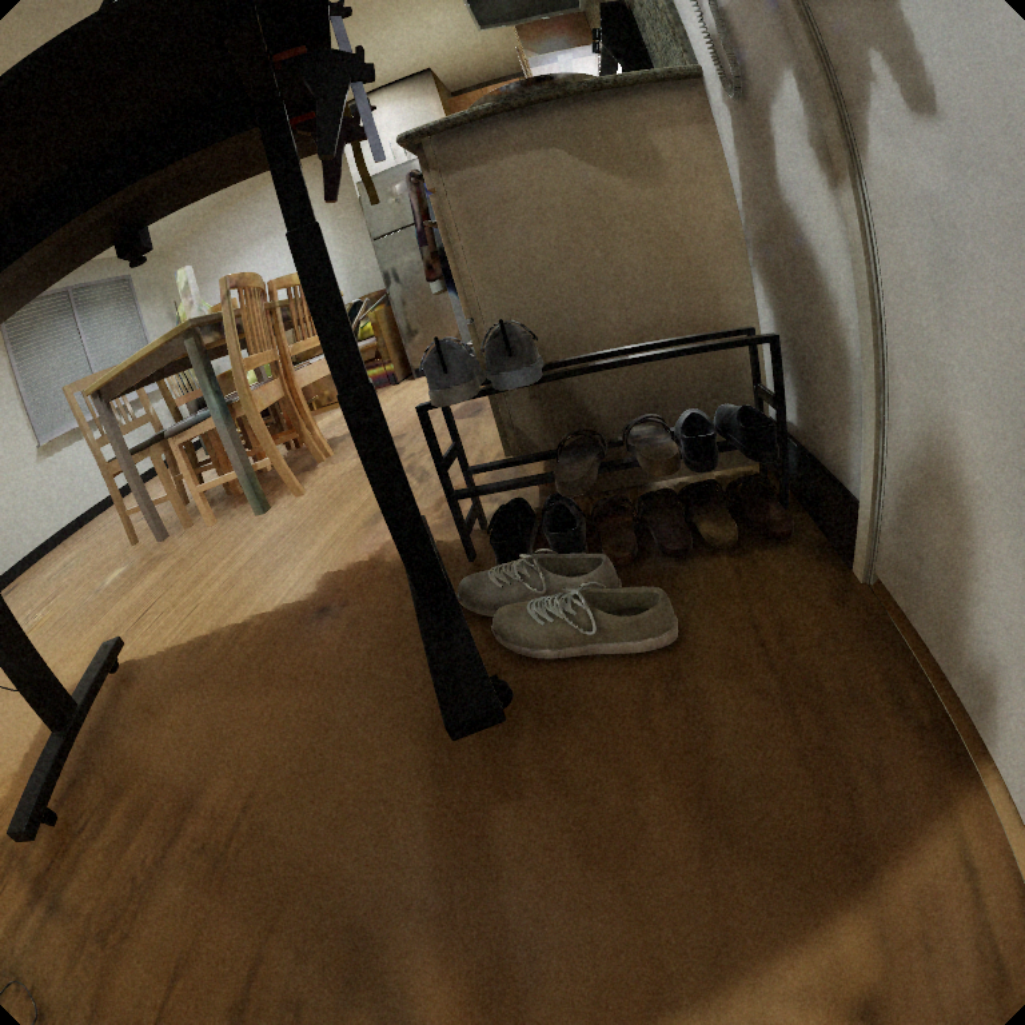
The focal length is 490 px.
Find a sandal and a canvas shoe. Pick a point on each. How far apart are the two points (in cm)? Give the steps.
Sandal: pixel (575, 465), depth ≈ 81.0 cm
Canvas shoe: pixel (591, 629), depth ≈ 62.2 cm
Gap across the image ≈ 23.1 cm
Depth gap = 81.0 - 62.2 = 18.8 cm
Total distance = √(gap across the image² + depth gap²) = √(23.1² + 18.8²) = 29.8 cm
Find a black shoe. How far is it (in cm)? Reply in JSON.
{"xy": [705, 453], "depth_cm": 69.3}
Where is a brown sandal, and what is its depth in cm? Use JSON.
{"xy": [621, 542], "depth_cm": 85.1}
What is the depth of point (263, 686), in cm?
74.9
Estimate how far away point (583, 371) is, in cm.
75.5
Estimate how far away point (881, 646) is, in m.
0.480
